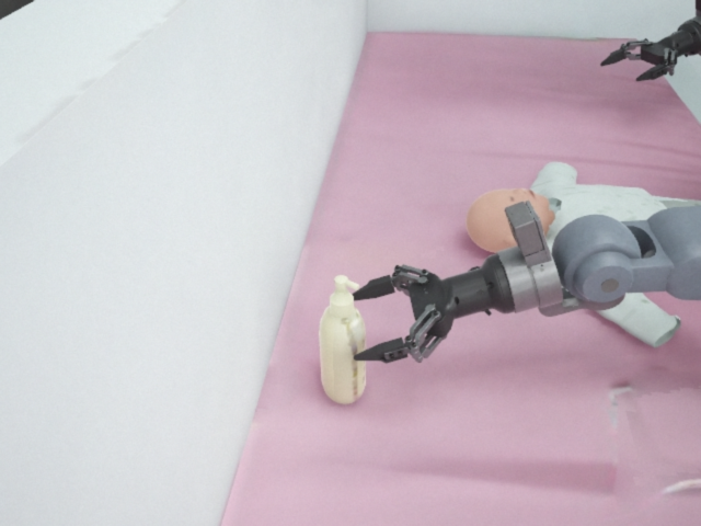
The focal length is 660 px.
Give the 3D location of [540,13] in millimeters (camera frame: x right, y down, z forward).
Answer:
(556, -729, 1939)

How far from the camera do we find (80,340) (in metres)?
0.374

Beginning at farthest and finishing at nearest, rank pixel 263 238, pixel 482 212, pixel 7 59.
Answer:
pixel 482 212 > pixel 263 238 > pixel 7 59

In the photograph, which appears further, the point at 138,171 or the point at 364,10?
the point at 364,10

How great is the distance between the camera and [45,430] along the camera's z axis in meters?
0.343

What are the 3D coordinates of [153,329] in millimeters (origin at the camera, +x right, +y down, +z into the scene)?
(-142, 48, 480)

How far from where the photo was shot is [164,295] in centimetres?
49.8

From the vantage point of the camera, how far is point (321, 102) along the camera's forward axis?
3.942ft

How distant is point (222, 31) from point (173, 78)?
0.134 metres

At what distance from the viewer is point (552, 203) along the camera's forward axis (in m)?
1.072

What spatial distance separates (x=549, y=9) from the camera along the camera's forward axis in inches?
75.96

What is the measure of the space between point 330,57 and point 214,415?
2.759 feet

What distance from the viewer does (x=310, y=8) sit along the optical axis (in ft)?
3.398

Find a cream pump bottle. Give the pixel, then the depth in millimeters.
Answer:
(333, 334), 762 millimeters

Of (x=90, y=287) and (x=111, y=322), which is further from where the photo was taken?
(x=111, y=322)

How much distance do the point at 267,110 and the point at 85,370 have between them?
48.0 centimetres

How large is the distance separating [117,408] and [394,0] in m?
1.790

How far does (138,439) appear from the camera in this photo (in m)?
0.464
